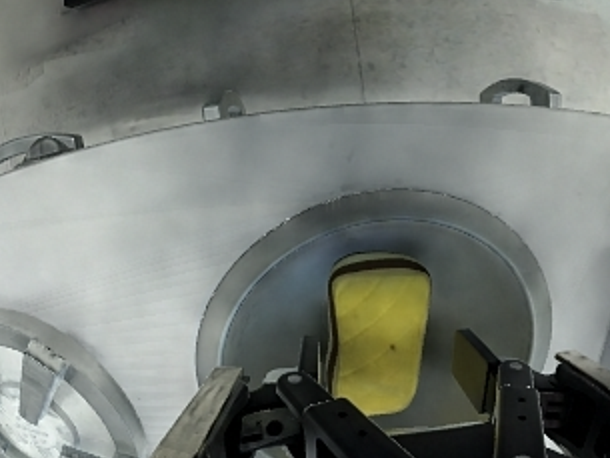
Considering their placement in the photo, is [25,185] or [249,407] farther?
[25,185]

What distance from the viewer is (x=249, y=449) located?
0.349 ft

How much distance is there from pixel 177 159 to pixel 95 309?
0.073m

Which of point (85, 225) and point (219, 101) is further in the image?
point (219, 101)

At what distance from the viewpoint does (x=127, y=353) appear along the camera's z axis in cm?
15.2

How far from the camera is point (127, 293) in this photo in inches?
5.65

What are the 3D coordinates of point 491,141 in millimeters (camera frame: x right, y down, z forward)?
(67, -34, 129)

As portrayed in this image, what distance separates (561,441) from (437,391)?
109 millimetres

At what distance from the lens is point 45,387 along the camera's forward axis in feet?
0.413

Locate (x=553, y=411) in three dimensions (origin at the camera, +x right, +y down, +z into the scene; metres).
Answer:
(0.084, 0.059, 0.102)

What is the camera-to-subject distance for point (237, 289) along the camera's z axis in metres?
0.141

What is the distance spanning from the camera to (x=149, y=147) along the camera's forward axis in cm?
12.8

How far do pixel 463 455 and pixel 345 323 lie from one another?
99 mm

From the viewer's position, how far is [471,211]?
0.440ft

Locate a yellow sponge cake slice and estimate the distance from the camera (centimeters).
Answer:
[369, 347], 16.8 centimeters

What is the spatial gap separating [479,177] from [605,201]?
0.067 metres

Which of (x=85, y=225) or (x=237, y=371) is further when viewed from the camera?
(x=85, y=225)

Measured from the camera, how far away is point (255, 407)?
0.349 feet
